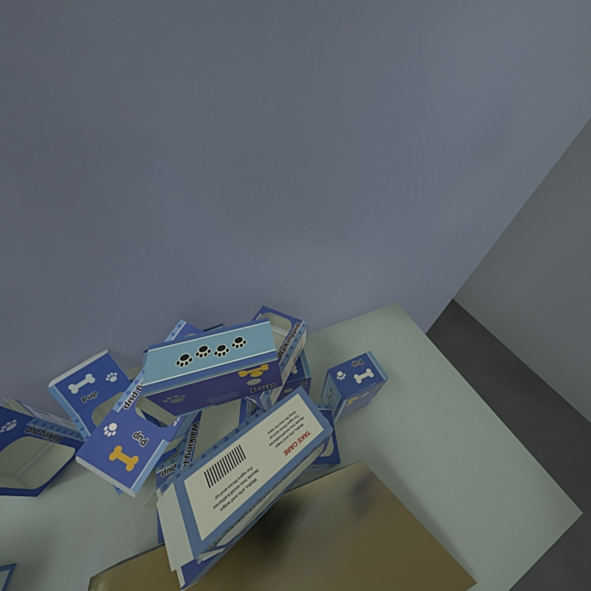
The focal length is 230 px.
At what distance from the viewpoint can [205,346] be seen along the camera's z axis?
34.5cm

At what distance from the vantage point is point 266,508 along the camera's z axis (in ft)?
1.167

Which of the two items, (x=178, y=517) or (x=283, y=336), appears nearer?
(x=178, y=517)

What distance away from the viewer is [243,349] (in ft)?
1.113

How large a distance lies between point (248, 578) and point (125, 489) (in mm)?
225

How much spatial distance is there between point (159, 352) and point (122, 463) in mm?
200

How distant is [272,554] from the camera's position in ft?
1.162

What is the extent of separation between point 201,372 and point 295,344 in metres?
0.196

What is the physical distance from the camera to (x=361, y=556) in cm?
36.8

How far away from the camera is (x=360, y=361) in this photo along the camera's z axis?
51.5 centimetres

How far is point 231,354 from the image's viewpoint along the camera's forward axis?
334mm

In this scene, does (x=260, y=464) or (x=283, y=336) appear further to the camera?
(x=283, y=336)

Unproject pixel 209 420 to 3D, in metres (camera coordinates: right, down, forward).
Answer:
(-0.189, 0.310, 0.534)

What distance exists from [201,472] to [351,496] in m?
0.288

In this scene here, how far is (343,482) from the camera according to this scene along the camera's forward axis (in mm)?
399

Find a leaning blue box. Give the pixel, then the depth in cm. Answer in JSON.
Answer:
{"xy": [181, 378], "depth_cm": 31.5}

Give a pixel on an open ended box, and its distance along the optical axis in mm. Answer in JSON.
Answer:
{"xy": [209, 492], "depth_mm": 254}

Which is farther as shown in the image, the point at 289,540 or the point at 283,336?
the point at 283,336

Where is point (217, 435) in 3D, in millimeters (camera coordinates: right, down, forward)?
(-165, 331, 513)
